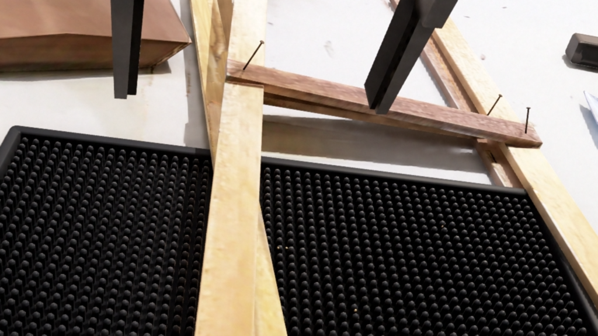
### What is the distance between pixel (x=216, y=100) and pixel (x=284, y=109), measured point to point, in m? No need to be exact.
0.05 m

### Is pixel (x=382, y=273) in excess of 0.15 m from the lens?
Yes

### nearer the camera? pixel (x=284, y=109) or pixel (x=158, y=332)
Pixel (x=158, y=332)

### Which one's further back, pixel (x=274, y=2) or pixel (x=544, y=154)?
Pixel (x=274, y=2)

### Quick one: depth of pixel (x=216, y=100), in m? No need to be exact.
0.44 m

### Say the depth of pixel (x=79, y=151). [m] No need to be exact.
0.39 m

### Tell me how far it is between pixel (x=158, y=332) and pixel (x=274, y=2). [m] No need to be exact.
0.36 m

